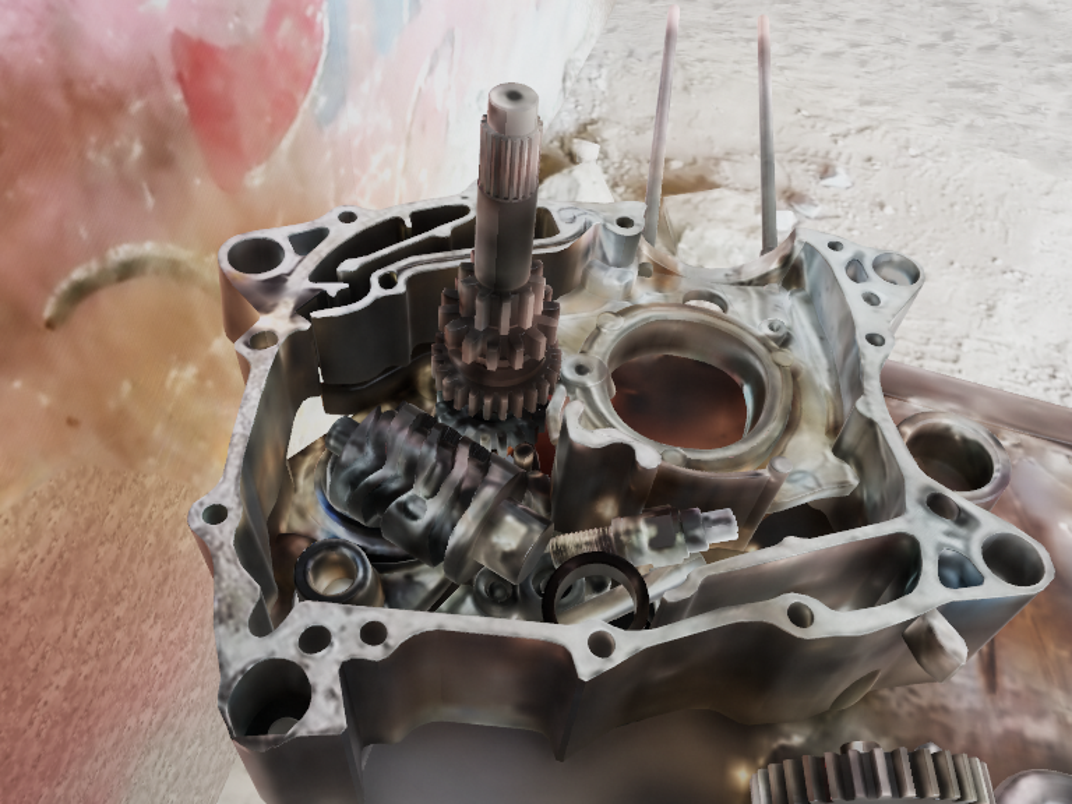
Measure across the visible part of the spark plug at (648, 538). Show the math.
Physical size ≈ 5.8 cm
Opposite edges: (551, 556), (736, 522)
Apparent size = √((736 - 551)² + (556 - 522)²) = 188 px
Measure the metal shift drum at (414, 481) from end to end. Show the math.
Physical size ≈ 7.9 cm
Opposite edges: (328, 430), (539, 556)
Apparent size = √((539 - 328)² + (556 - 430)²) = 246 px
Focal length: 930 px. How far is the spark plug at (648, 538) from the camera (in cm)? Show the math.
Distance from the camera = focal length × physical size / apparent size = 930 × 5.8 / 188 = 28.7 cm
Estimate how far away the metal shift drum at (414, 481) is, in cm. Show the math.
Distance from the camera = focal length × physical size / apparent size = 930 × 7.9 / 246 = 29.9 cm
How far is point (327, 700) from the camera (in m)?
0.222
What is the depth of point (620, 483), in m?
0.293
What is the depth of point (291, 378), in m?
0.306
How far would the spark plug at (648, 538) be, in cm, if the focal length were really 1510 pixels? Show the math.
Distance from the camera = focal length × physical size / apparent size = 1510 × 5.8 / 188 = 46.6 cm
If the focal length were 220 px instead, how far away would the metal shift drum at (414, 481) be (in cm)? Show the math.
Distance from the camera = focal length × physical size / apparent size = 220 × 7.9 / 246 = 7.1 cm
